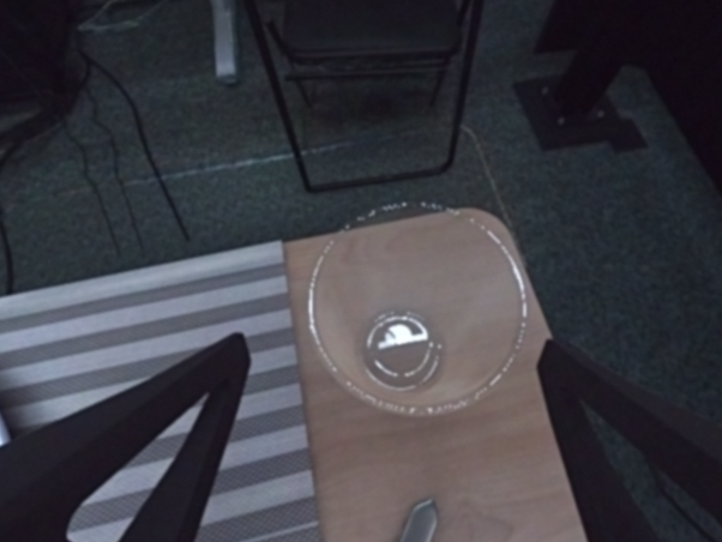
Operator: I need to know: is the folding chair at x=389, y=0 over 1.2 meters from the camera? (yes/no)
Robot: No
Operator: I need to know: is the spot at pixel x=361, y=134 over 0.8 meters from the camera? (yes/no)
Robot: Yes
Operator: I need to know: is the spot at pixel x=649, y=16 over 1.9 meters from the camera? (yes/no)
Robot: No
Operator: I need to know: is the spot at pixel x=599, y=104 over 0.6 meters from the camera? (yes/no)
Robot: Yes
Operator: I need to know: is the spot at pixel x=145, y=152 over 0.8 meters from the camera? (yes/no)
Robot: Yes
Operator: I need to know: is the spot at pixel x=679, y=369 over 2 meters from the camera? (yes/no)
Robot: No
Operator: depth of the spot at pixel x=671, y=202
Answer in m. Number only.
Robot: 1.003
